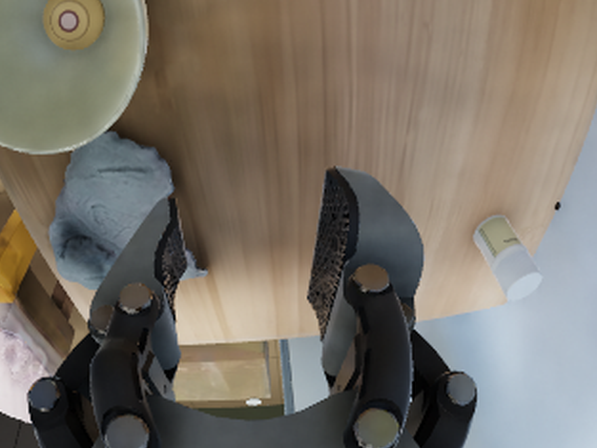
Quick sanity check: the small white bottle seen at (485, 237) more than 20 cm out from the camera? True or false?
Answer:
True
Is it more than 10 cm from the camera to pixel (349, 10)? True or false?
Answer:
True
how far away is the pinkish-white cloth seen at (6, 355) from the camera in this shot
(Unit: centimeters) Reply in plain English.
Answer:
It's about 61.9 cm away.
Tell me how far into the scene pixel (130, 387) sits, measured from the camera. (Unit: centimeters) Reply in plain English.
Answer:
Depth: 5.8 cm.
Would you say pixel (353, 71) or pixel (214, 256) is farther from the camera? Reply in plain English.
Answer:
Pixel (214, 256), by depth.
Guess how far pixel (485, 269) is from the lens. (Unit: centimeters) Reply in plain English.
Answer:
36.7 cm or so.
